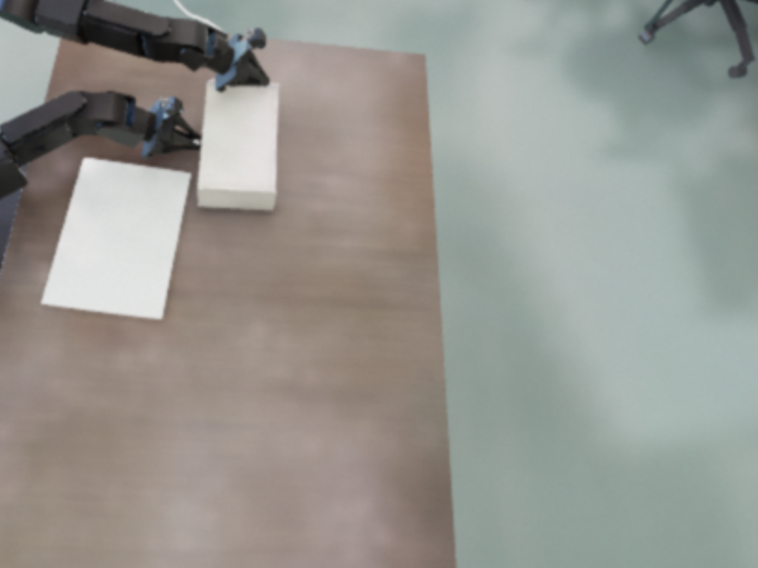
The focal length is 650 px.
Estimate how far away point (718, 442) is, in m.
1.905
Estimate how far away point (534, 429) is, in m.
1.864
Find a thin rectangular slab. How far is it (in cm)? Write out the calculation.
Pixel: (101, 240)
Edges: (101, 311), (131, 163)
Apparent size = sqrt((131 - 101)^2 + (311 - 163)^2) = 151 px
True size ≈ 29.4 cm
Depth = focal length * true size / apparent size = 650 * 29.4 / 151 = 126.6 cm
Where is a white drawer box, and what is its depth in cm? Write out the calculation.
Pixel: (238, 153)
Edges: (197, 144), (276, 145)
Apparent size = sqrt((276 - 197)^2 + (145 - 144)^2) = 79 px
True size ≈ 15.0 cm
Depth = focal length * true size / apparent size = 650 * 15.0 / 79 = 123.4 cm
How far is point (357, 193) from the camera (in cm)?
129.3
